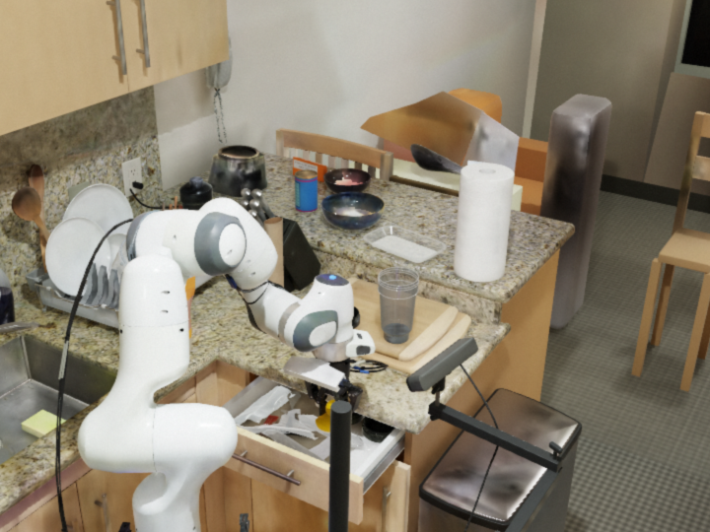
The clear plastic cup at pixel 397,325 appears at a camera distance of two hundred twenty-one centimetres.
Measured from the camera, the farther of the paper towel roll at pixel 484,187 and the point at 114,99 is the point at 114,99.
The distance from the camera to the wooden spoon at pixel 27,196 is two hundred twenty-seven centimetres.
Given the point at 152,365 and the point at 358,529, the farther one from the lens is the point at 358,529.
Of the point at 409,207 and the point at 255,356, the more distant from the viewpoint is the point at 409,207.
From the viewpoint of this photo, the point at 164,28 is two hundred twenty-eight centimetres away.
